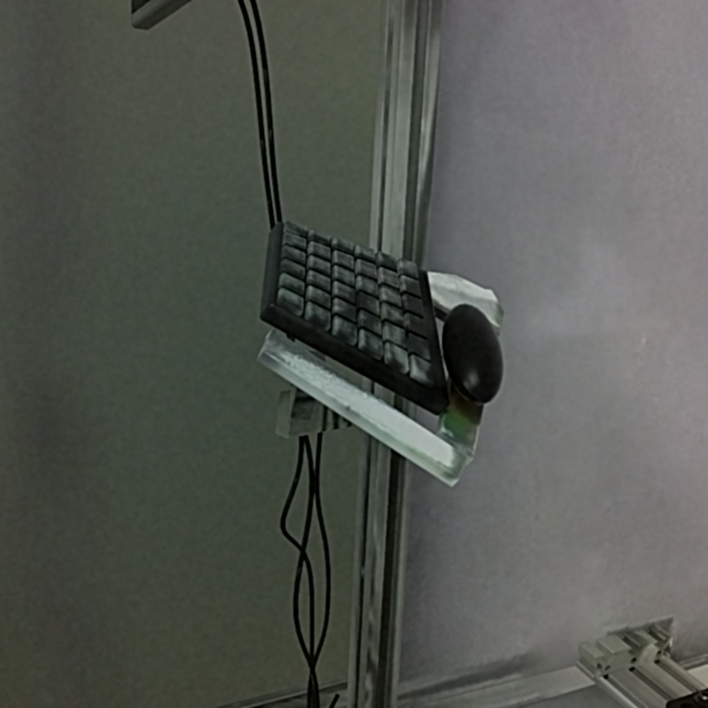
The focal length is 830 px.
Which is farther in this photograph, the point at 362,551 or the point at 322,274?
the point at 362,551

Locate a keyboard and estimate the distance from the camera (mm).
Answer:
(384, 336), 403 mm

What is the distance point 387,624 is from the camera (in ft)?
2.050

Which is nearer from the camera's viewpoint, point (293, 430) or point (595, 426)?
point (293, 430)

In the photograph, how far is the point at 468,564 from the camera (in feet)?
2.192

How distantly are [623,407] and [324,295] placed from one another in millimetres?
386

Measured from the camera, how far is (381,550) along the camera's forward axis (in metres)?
0.596

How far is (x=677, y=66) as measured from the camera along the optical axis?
0.627 meters

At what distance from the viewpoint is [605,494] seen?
70.7 cm

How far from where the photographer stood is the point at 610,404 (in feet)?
2.244

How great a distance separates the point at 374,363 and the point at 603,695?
47.8 centimetres

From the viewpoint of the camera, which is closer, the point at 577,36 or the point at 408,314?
the point at 408,314

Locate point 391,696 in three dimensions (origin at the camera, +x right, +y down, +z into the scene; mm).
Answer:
(29, 264, 635)

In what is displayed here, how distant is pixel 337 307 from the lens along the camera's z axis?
395 mm

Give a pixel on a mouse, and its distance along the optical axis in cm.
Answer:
(479, 366), 40.3 cm

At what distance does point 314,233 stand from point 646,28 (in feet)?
1.126

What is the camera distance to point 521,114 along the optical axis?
1.918 ft

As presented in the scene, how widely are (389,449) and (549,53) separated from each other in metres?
0.300

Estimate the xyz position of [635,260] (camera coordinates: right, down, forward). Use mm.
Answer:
(224, -74, 657)
